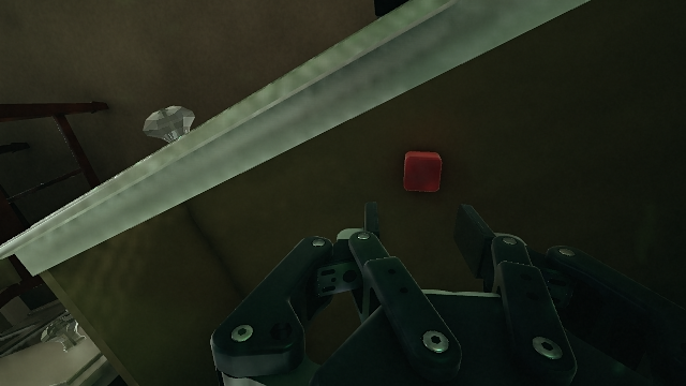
The approach-axis offset between the TCP and the red cube @ (416, 171) is 2 inches.
In the wrist camera image, pointing straight at the red cube @ (416, 171) requires the gripper to move up.
The side offset from the fingertips to the spot at (674, 189) works out to 8 inches to the right.
The gripper is lined up with the spot at (550, 179) once it moves 4 inches to the right and 0 inches up.
Along its own axes, the gripper should go toward the spot at (531, 79) by 3 inches to the right and 3 inches up.
The along-axis distance from the fingertips to the spot at (531, 79) works out to 3 inches.
The along-axis distance from the fingertips to the spot at (550, 179) works out to 3 inches.
